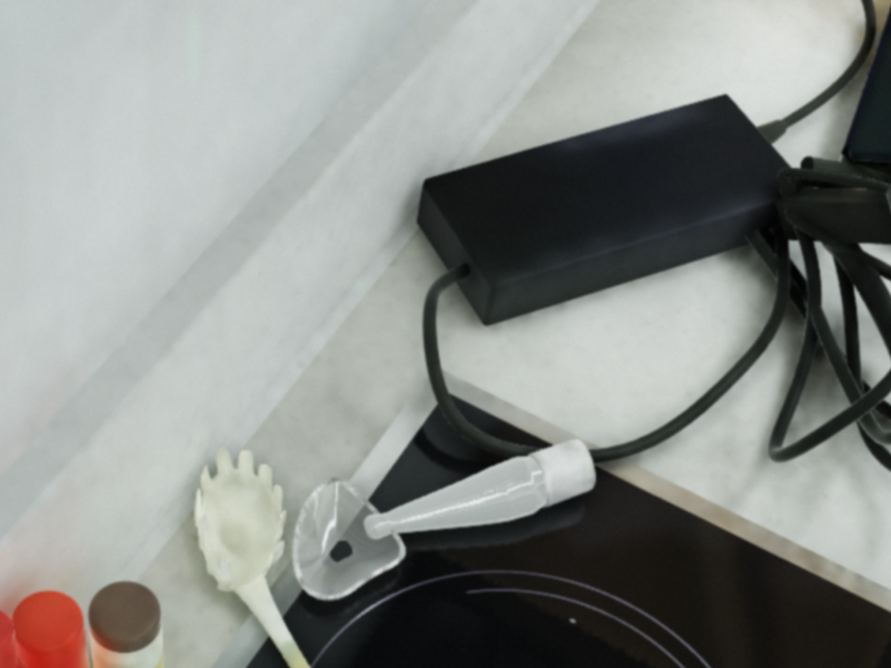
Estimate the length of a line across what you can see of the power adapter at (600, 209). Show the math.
Real size ≈ 16.8 cm
Edge pixels: (438, 257), (782, 157)
Size in the image = √((782 − 438)² + (257 − 157)²) = 358 px
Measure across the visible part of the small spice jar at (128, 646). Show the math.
Real size ≈ 2.5 cm
Edge pixels: (91, 650), (162, 644)
Size in the image = √((162 − 91)² + (650 − 644)²) = 71 px
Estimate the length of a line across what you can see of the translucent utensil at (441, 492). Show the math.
Real size ≈ 10.9 cm
Edge pixels: (292, 557), (541, 449)
Size in the image = √((541 − 292)² + (557 − 449)²) = 271 px
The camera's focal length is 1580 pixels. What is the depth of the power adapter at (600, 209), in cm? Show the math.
Distance from the camera = focal length × real size / size in the image = 1580 × 16.8 / 358 = 74.1 cm
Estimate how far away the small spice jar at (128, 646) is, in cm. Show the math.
Distance from the camera = focal length × real size / size in the image = 1580 × 2.5 / 71 = 55.6 cm
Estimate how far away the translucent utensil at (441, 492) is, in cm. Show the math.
Distance from the camera = focal length × real size / size in the image = 1580 × 10.9 / 271 = 63.5 cm
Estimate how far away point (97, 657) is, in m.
0.55
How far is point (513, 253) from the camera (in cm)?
68.2
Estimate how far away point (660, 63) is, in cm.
80.1
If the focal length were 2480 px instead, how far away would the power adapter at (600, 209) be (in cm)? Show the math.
Distance from the camera = focal length × real size / size in the image = 2480 × 16.8 / 358 = 116.4 cm
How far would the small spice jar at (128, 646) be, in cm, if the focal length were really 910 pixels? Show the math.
Distance from the camera = focal length × real size / size in the image = 910 × 2.5 / 71 = 32.0 cm
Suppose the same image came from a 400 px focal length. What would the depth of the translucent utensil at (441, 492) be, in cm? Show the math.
Distance from the camera = focal length × real size / size in the image = 400 × 10.9 / 271 = 16.1 cm
